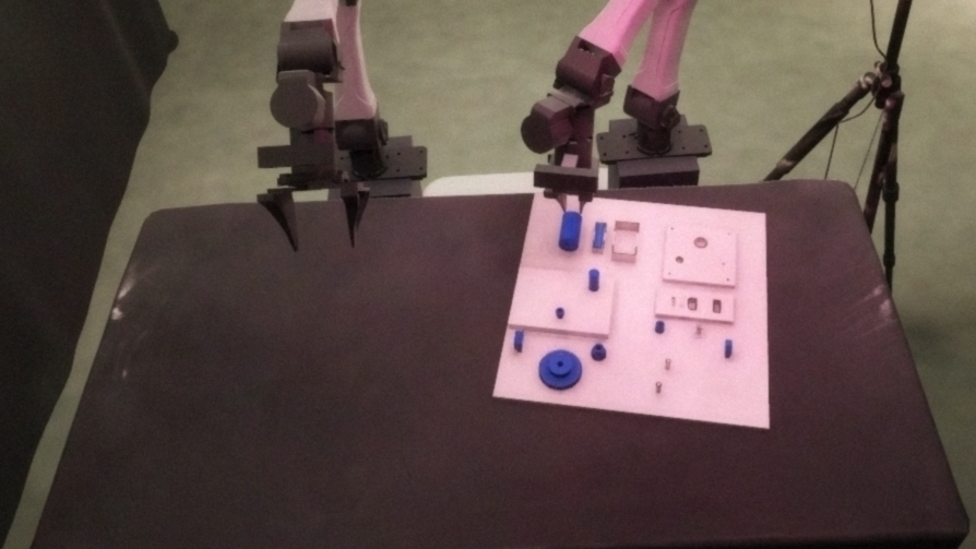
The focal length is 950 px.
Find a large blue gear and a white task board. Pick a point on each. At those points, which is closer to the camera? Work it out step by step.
Large blue gear: at (552, 374), depth ≈ 134.5 cm
White task board: at (688, 247), depth ≈ 150.5 cm
Compare the depths: 134.5 < 150.5
Closer to the camera: large blue gear
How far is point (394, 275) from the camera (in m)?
1.50
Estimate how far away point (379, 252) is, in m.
1.53
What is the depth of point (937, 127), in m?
2.74
